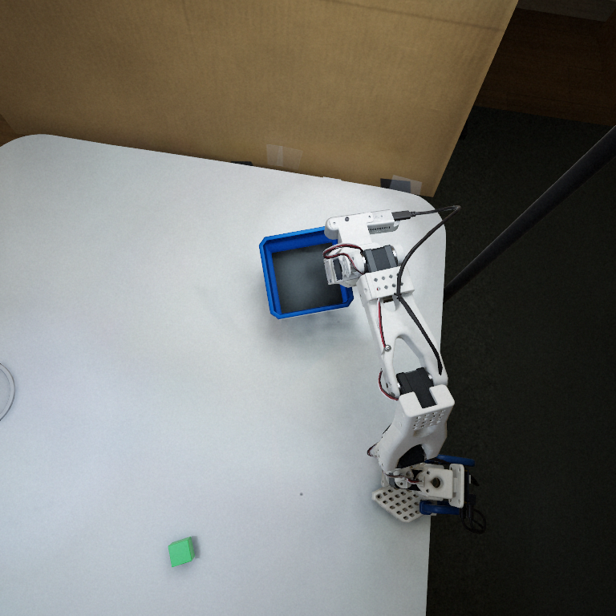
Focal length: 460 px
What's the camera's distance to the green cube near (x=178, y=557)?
0.576 metres from the camera.
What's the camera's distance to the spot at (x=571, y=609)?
1.279 metres from the camera.
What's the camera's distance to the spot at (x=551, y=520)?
1.344 metres from the camera.
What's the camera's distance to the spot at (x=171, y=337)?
0.681 metres from the camera.
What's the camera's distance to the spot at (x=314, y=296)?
0.668 metres from the camera.
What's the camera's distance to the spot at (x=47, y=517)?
0.601 metres from the camera.
